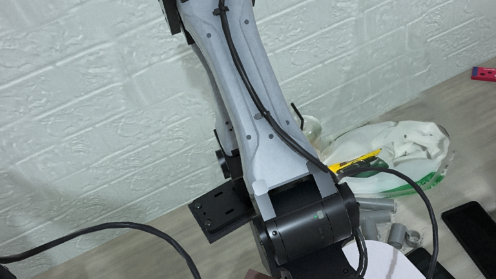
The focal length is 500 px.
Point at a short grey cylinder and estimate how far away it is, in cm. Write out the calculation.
Pixel: (399, 231)
Edges: (389, 231), (418, 245)
Apparent size = sqrt((418 - 389)**2 + (245 - 231)**2) = 32 px
True size ~ 6.0 cm
Depth = focal length * true size / apparent size = 500 * 6.0 / 32 = 93.8 cm
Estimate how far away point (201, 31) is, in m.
0.418
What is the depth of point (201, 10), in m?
0.416
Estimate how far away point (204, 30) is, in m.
0.416
